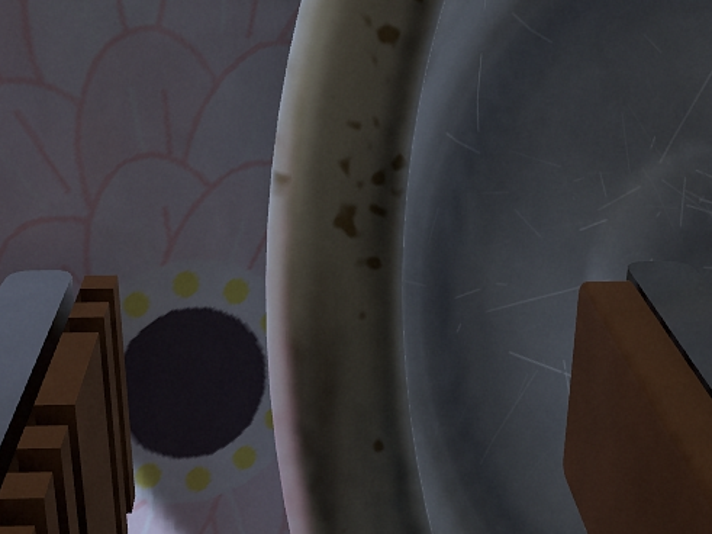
| farther target (the spot at column 445, row 58, the spot at column 657, row 79) | spot at column 657, row 79 |
| depth order the spot at column 325, row 270 vs the spot at column 563, row 363 - farther | spot at column 563, row 363 |
| estimated depth of the spot at column 274, row 482 (cm) | 16.9 |
| Distance (the spot at column 274, row 482, the spot at column 657, row 79) (cm) | 8.2 |
| dist the spot at column 247, row 264 to the spot at column 474, row 295 (cm) | 3.2 |
| measured depth of the spot at column 474, row 295 (cm) | 16.1 |
| line length the spot at column 445, row 58 to the spot at column 563, row 363 (cm) | 4.7 |
